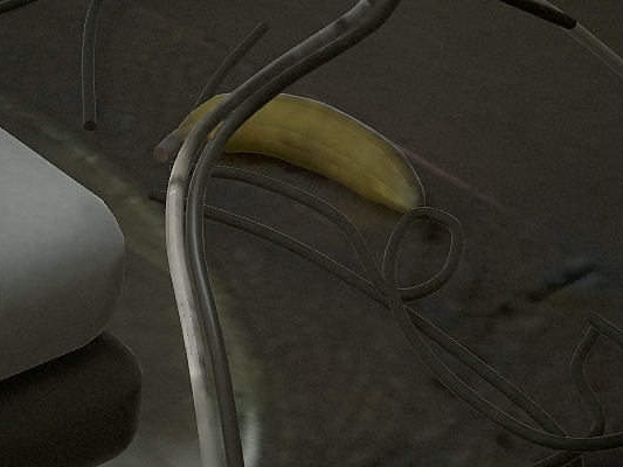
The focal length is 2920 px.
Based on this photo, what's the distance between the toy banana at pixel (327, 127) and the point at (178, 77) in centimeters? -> ~15 cm
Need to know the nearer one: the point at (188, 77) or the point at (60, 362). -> The point at (60, 362)
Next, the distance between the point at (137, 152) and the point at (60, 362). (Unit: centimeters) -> ~39 cm
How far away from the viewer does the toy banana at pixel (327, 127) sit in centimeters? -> ~178 cm
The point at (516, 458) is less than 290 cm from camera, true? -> Yes
